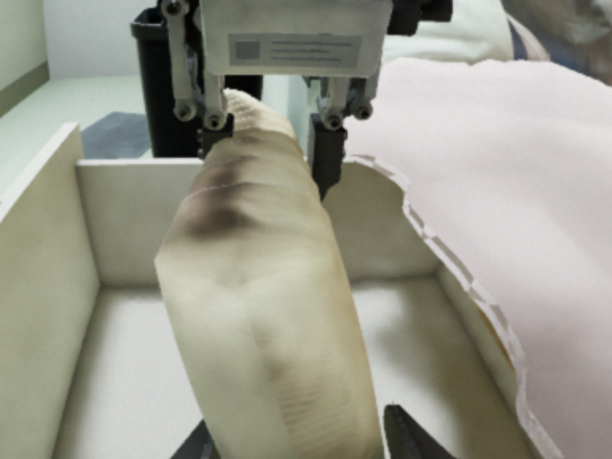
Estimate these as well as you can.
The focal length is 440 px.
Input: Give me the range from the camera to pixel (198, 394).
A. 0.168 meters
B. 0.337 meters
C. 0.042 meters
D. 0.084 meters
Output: D
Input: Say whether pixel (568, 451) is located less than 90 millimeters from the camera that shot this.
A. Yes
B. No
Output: B
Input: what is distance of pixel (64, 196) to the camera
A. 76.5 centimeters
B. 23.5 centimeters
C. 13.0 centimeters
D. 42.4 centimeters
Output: D
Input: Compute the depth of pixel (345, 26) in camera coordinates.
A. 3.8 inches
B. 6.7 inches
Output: A
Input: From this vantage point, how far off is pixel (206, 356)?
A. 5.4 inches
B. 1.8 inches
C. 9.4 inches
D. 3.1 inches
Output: D
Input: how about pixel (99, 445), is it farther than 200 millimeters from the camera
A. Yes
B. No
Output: A
